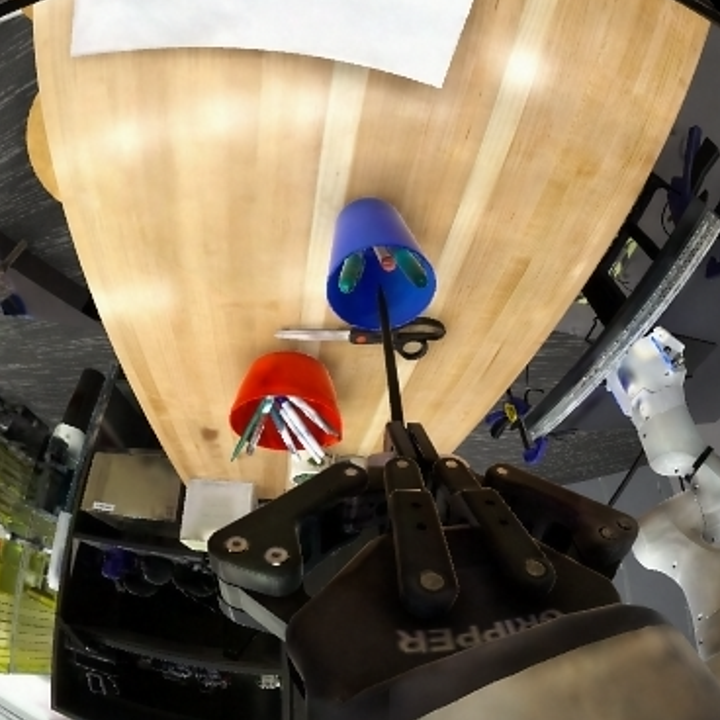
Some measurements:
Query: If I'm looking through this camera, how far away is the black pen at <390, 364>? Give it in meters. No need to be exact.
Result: 0.20 meters
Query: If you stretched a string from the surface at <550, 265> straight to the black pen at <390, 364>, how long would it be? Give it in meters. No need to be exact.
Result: 0.28 meters
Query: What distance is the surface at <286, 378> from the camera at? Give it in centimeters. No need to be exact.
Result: 40 centimeters
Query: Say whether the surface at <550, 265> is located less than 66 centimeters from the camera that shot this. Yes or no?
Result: Yes
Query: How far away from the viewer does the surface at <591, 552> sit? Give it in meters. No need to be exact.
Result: 0.08 meters
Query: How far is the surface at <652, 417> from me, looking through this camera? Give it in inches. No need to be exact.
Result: 19 inches
